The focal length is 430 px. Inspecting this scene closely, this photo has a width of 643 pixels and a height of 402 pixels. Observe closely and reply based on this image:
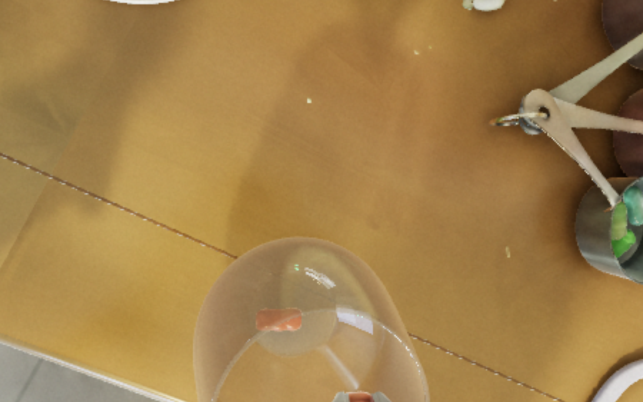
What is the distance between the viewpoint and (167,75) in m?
0.22

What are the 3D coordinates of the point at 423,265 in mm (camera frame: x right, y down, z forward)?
(60, 37, 251)

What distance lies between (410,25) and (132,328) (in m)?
0.23

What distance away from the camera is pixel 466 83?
0.25 meters

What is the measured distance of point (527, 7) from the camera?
0.25 m

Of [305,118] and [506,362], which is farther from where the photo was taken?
[506,362]

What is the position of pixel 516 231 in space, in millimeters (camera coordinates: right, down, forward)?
(120, 18, 260)

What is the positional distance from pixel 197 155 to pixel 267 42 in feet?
0.24

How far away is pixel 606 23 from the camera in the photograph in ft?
0.85

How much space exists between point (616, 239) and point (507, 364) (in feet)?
0.34

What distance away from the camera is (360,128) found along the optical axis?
240 millimetres

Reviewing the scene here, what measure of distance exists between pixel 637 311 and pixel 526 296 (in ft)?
0.27

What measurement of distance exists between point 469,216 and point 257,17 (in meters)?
0.17

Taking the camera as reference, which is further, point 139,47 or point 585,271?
point 585,271

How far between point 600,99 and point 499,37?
0.263 feet

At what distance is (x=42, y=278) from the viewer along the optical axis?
0.713 feet

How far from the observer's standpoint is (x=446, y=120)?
249 mm

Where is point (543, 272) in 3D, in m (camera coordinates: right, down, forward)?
(0.139, 0.044, 0.264)

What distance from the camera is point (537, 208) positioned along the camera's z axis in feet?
0.86

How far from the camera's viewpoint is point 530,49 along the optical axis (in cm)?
25.6

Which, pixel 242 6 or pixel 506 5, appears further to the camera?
pixel 506 5
